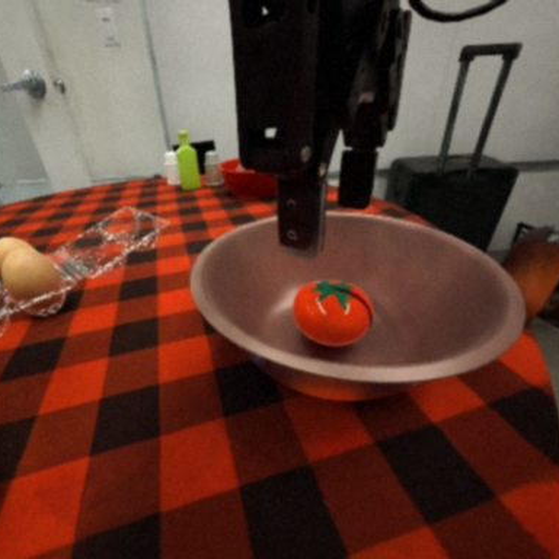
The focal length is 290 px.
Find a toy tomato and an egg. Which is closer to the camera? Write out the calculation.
Toy tomato: at (338, 286), depth ≈ 22.2 cm
Egg: at (21, 280), depth ≈ 25.8 cm
Compare the depths: 22.2 < 25.8
Closer to the camera: toy tomato
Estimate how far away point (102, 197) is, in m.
0.661
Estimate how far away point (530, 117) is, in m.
1.288
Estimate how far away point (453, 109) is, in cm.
99.6
